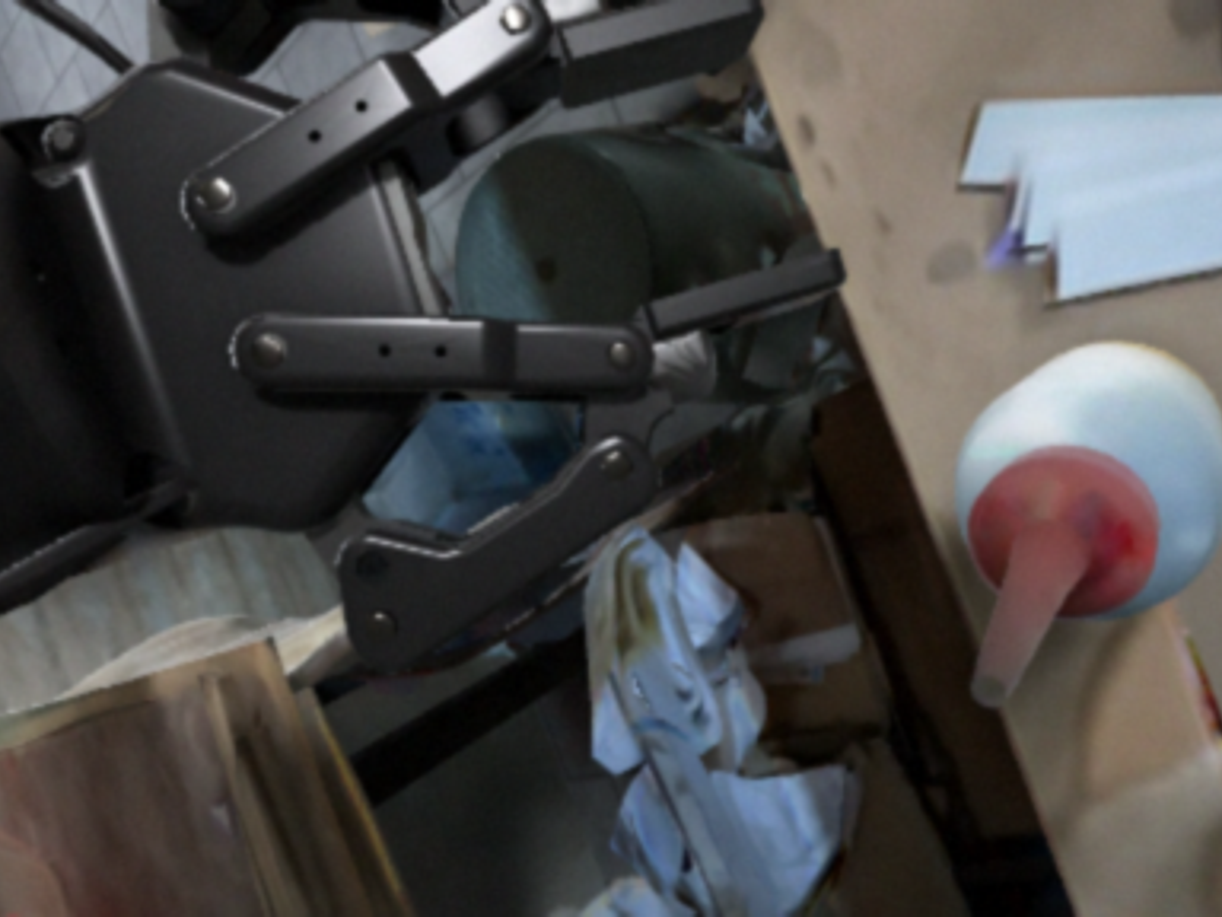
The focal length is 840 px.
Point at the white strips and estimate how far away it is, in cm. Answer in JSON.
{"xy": [1093, 160], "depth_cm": 22.3}
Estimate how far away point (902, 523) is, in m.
0.85
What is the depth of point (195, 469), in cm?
14.0
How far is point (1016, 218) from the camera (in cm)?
23.6
